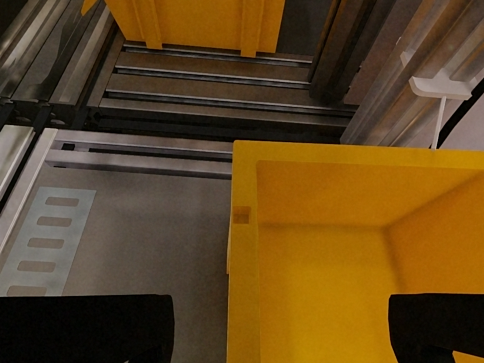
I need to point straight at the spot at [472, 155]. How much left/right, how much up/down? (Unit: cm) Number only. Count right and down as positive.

[9.1, -4.9]

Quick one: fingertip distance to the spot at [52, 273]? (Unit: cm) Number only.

15.2

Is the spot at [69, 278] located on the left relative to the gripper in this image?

yes

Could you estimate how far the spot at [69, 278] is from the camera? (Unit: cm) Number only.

16.1

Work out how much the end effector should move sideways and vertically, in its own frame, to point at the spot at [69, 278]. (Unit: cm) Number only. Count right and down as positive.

[-11.2, 1.9]

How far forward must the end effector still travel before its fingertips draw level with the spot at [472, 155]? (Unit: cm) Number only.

4.9

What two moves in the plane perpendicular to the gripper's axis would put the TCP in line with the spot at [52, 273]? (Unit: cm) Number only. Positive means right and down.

[-12.2, 1.6]

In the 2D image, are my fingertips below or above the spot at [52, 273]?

below

